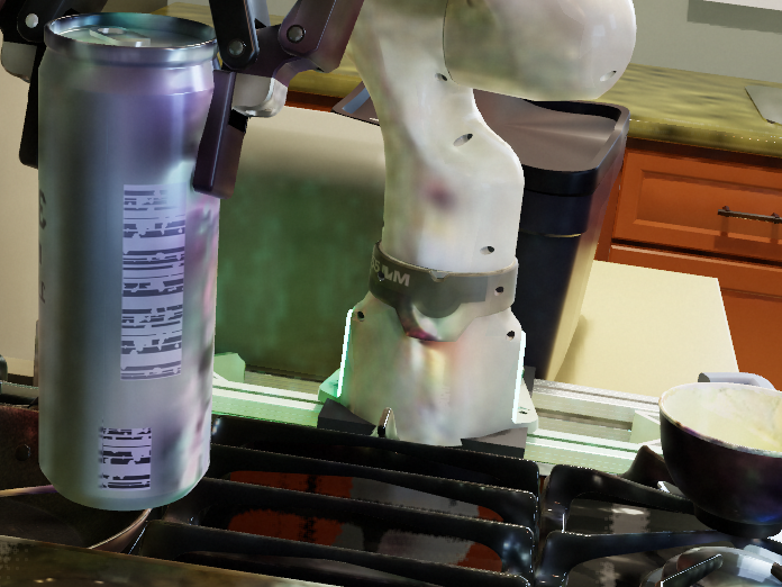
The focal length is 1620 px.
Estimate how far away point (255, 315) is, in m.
1.463
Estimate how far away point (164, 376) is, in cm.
51.7
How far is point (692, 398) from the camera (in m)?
0.974
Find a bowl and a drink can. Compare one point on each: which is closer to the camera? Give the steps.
Bowl: at (728, 457), depth ≈ 88.5 cm
Drink can: at (139, 439), depth ≈ 52.1 cm
Comparison: 52.1 < 88.5
Closer: drink can
